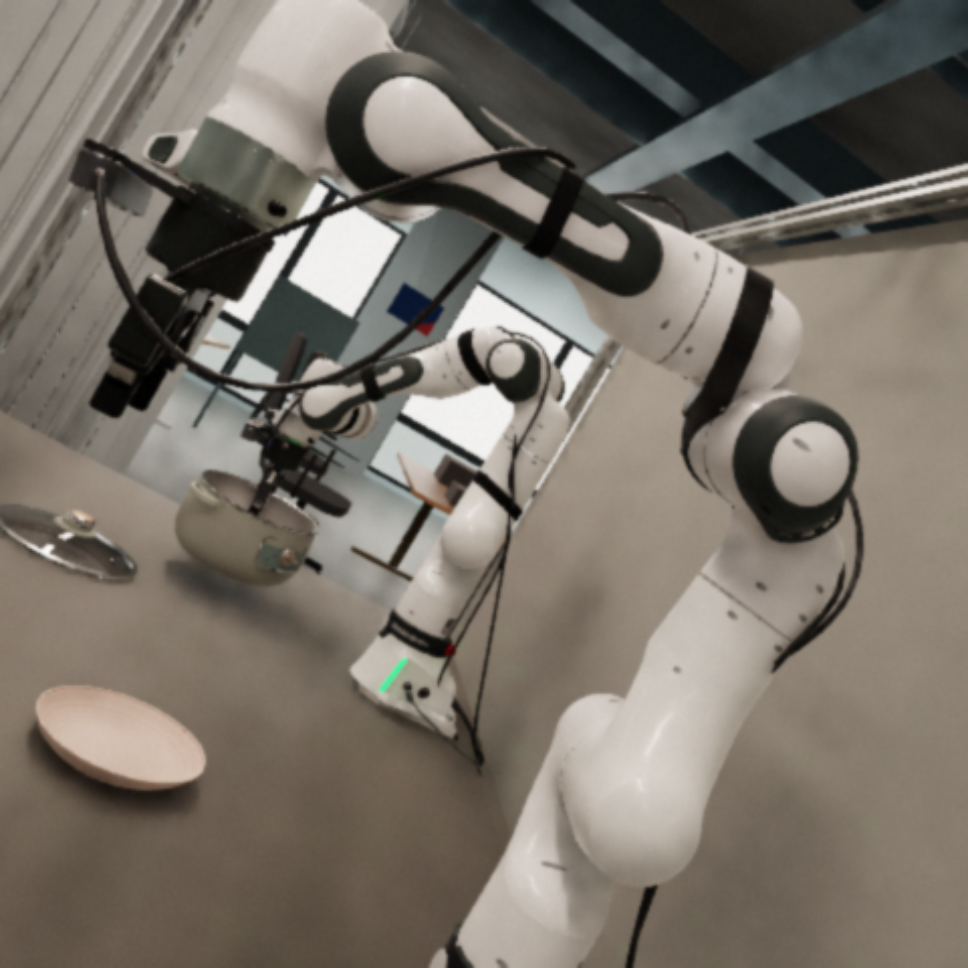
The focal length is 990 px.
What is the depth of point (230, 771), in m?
1.301
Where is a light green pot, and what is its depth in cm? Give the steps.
Location: (210, 529)
Edges: (181, 502), (304, 559)
Span in the image = √((304 - 181)² + (559 - 502)²) = 136 px
Actual span ≈ 24.8 cm
Depth = focal length · actual span / span in the image = 990 · 24.8 / 136 = 180.5 cm
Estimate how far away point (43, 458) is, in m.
2.114
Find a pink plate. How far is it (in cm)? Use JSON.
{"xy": [103, 720], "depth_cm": 122.2}
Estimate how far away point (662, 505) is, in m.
1.839
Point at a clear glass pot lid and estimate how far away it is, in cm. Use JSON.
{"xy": [103, 555], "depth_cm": 170.1}
